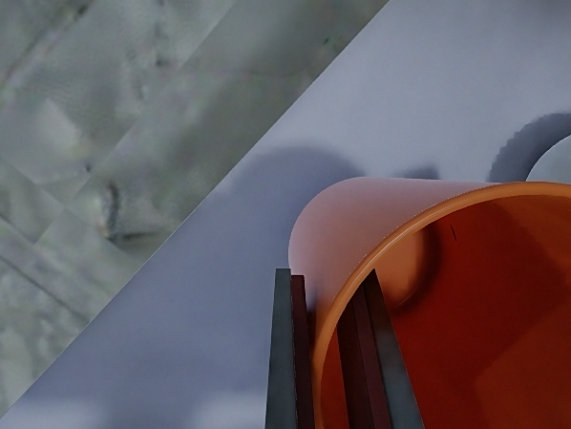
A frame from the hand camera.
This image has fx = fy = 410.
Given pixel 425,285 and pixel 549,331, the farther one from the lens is pixel 425,285.
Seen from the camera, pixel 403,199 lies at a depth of ten centimetres.
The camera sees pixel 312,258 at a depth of twelve centimetres.
